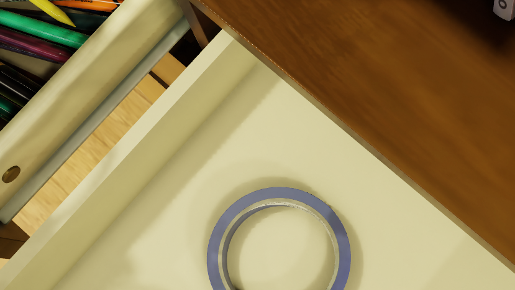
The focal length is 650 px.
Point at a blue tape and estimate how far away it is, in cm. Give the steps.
Location: (286, 196)
Edge pixels: (207, 259), (350, 259)
Size in pixels = 350 - 207 = 143 px
Actual size ≈ 9.6 cm
Depth = focal length · actual size / size in pixels = 650 · 9.6 / 143 = 43.6 cm
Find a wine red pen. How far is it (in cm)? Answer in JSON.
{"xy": [19, 37], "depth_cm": 46.8}
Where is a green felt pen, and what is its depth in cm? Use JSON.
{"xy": [11, 20], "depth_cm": 47.0}
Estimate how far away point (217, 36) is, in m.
0.413
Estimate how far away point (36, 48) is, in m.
0.467
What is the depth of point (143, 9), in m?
0.417
